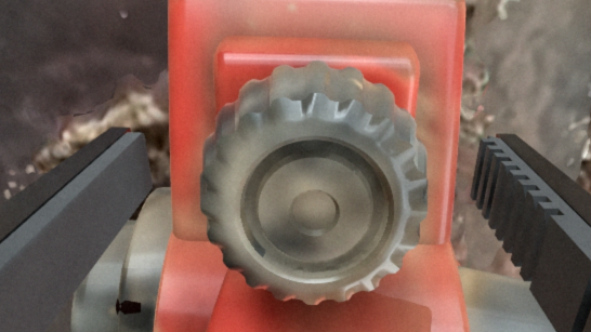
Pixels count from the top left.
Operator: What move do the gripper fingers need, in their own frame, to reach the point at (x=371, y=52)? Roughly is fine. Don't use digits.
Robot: Right one centimetre, up two centimetres, forward three centimetres
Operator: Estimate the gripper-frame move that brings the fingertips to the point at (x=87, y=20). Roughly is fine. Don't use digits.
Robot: Left seven centimetres, up two centimetres, forward eight centimetres
